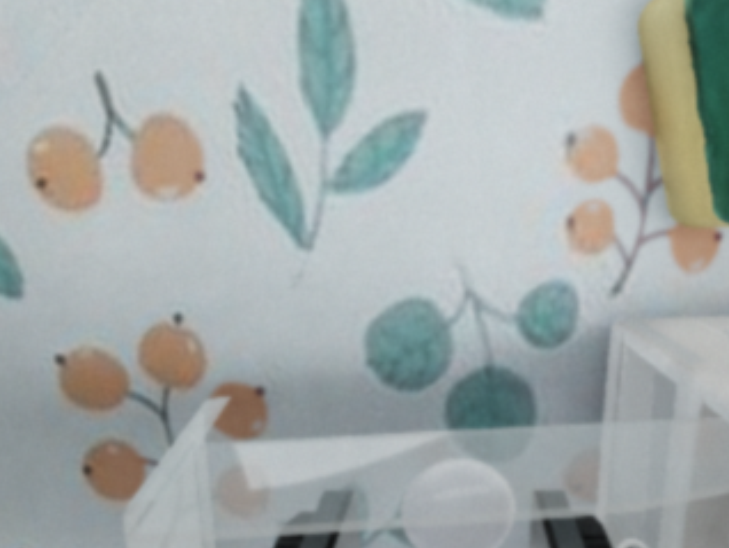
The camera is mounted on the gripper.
pixel x=707, y=145 camera distance: 194 millimetres
distance camera to pixel x=665, y=97: 209 millimetres
camera-to-pixel x=562, y=521 distance: 130 millimetres
pixel x=549, y=523 depth from viewpoint: 130 millimetres
pixel x=562, y=521 to pixel x=549, y=523 dist: 3 millimetres
